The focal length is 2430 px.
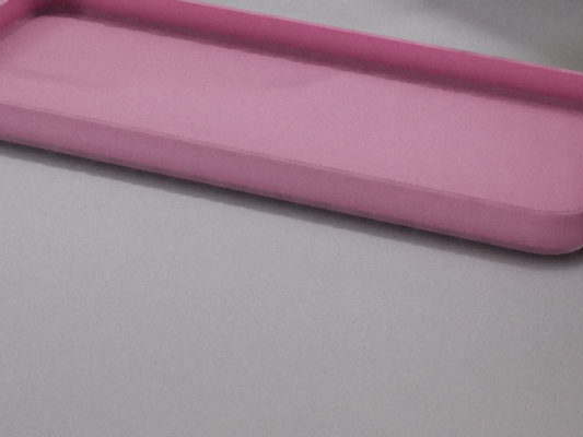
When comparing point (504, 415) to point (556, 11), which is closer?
point (504, 415)

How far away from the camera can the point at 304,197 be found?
19.89 inches

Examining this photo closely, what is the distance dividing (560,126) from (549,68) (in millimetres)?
16

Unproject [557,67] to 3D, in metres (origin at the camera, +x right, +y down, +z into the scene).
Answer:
(0.064, -0.036, 0.584)

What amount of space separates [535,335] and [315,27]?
0.139 meters

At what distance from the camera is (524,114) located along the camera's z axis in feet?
1.816

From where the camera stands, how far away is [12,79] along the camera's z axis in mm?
561

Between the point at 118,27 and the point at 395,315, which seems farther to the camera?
the point at 118,27

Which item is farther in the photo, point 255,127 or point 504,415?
point 255,127

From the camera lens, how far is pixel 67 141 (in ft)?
1.716

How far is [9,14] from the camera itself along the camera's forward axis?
586mm

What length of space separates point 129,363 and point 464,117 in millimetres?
135

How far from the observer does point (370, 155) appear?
0.530 metres

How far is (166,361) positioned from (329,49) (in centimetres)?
14.9

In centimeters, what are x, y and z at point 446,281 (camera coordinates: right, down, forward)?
(3.1, 1.2, 48.1)

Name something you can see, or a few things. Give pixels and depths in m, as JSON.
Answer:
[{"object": "pink phone case", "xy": [459, 120], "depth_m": 0.549}]

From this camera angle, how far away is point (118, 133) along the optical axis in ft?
1.698

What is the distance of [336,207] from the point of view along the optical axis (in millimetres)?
504
